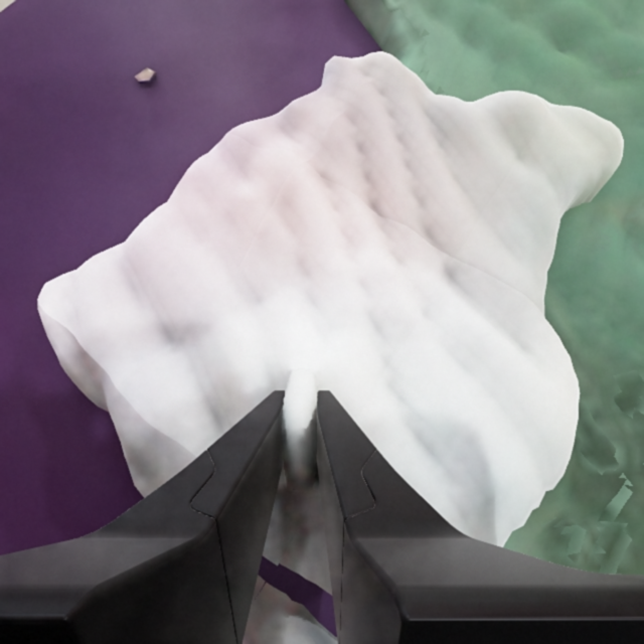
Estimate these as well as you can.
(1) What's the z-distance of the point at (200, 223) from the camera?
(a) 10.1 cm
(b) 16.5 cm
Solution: b
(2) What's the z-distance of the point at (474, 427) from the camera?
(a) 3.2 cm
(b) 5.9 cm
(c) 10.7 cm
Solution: c
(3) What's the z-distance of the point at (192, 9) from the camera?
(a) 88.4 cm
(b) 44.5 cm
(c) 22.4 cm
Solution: c
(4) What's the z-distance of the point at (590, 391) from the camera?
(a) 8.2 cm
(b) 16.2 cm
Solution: b
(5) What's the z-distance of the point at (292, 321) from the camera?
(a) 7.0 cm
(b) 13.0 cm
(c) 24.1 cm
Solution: b
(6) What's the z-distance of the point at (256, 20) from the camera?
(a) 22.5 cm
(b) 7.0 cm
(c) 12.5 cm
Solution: a
